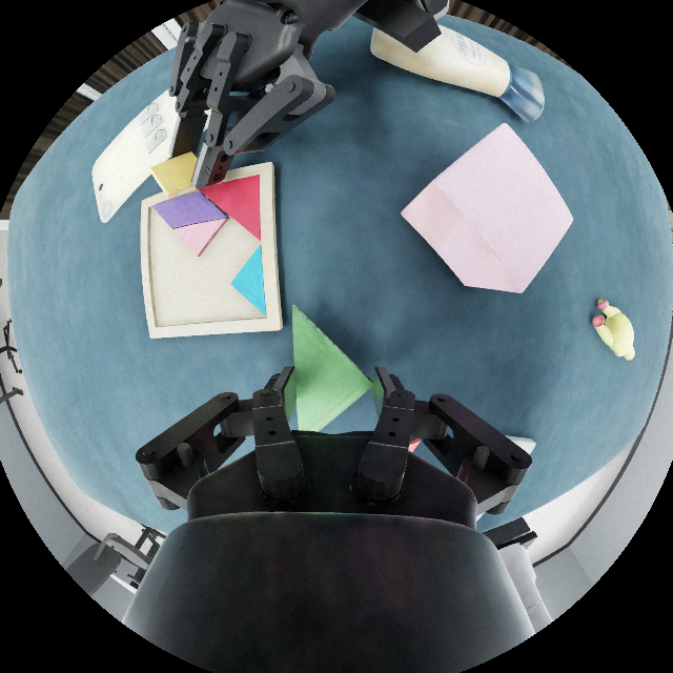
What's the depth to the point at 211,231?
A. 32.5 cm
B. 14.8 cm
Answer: B.
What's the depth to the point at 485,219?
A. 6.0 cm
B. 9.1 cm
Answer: B.
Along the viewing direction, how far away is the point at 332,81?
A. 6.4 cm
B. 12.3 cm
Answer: B.
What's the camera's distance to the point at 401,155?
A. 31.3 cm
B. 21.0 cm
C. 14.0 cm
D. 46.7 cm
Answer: C.
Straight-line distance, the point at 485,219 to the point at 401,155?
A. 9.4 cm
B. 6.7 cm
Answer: A.
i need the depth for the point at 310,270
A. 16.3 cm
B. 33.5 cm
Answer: A.
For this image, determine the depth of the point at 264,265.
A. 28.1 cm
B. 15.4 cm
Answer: B.
